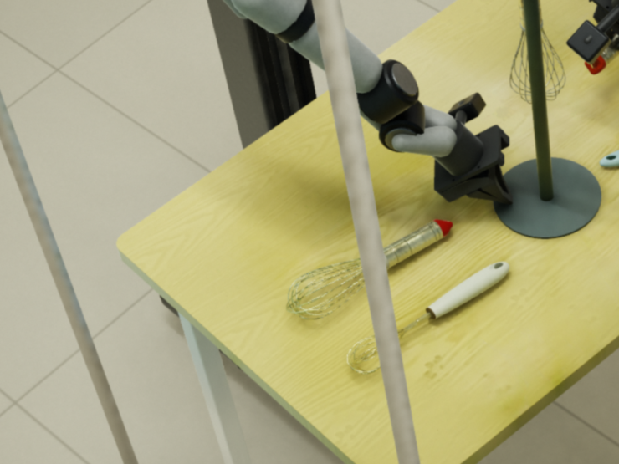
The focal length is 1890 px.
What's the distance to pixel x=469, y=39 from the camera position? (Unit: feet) Looks like 8.9 ft.
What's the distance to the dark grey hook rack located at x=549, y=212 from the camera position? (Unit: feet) Looks like 8.1 ft.
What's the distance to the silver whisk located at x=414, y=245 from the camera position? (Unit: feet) Looks like 8.0 ft.
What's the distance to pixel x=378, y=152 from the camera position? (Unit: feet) Looks like 8.5 ft.
